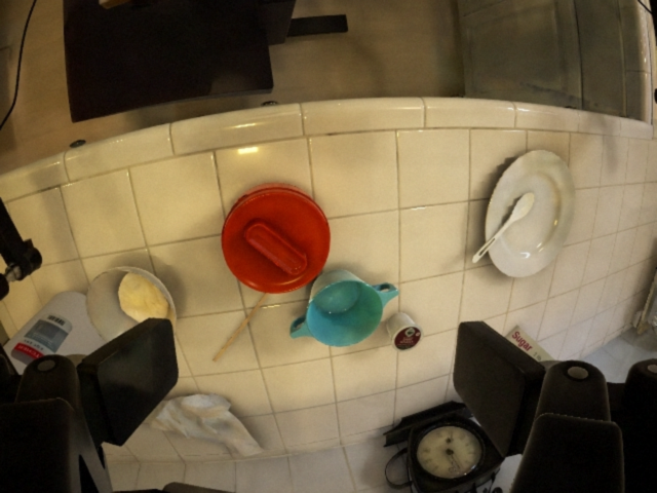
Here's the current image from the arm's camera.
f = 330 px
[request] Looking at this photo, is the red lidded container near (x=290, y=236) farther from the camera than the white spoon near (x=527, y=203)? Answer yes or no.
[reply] no
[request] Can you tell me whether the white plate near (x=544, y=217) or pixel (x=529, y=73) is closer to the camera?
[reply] the white plate near (x=544, y=217)
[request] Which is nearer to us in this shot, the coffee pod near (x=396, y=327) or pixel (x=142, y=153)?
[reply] pixel (x=142, y=153)
